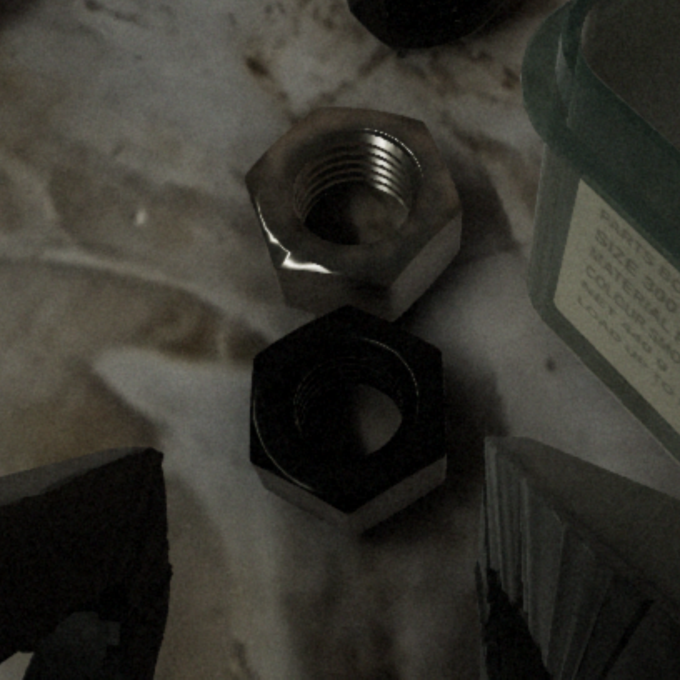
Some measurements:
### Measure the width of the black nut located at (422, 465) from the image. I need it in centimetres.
2.1 centimetres.

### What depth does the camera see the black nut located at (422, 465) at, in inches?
4.3 inches.

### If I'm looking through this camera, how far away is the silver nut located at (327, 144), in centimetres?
12.8 centimetres.

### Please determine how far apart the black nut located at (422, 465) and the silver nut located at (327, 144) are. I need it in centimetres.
4.2 centimetres.

